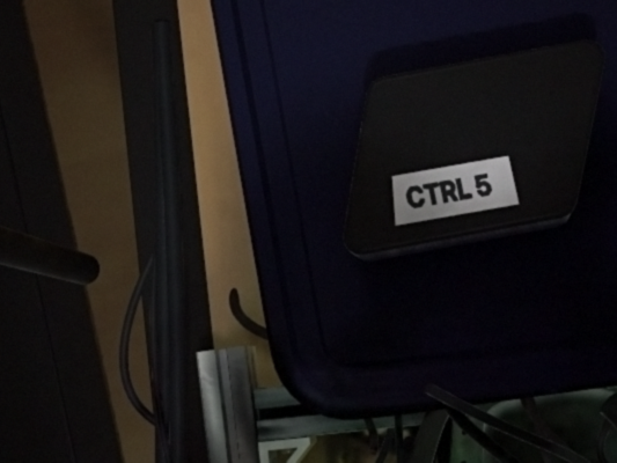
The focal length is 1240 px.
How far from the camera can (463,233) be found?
67.8 cm

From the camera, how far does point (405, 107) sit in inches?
27.16

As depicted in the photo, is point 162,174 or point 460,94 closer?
point 460,94

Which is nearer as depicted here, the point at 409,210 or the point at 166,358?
the point at 409,210

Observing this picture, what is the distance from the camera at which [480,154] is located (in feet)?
2.23

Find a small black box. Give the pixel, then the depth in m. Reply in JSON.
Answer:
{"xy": [505, 149], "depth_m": 0.679}

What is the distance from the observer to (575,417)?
2.611 ft

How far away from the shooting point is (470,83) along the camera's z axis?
686 millimetres

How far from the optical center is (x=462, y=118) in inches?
26.95

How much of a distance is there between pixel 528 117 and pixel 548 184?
0.04 metres

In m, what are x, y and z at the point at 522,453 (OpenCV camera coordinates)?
(0.136, 0.141, 0.787)

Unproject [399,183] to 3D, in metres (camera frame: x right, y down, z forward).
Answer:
(0.051, -0.027, 0.685)

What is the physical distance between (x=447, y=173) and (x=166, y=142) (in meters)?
0.33

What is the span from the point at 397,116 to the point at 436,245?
3.10 inches

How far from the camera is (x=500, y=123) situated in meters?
0.68

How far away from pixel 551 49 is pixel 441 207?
0.349 feet

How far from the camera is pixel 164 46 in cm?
96.7

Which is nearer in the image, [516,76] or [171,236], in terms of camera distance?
[516,76]
